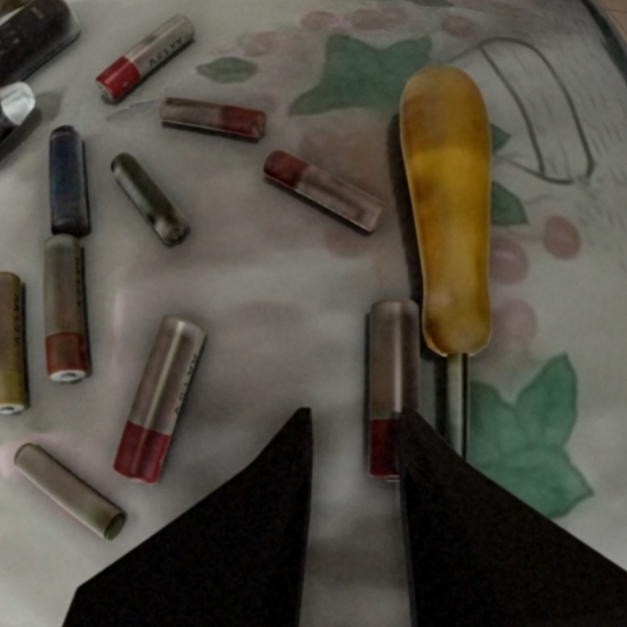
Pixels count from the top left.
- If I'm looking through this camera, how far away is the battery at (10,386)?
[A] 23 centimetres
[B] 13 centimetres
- B
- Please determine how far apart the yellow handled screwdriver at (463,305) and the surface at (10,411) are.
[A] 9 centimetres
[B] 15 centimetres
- B
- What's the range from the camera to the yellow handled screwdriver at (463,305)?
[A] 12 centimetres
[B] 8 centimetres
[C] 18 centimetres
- A
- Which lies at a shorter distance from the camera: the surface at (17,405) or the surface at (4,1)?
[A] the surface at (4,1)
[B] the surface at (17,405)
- B
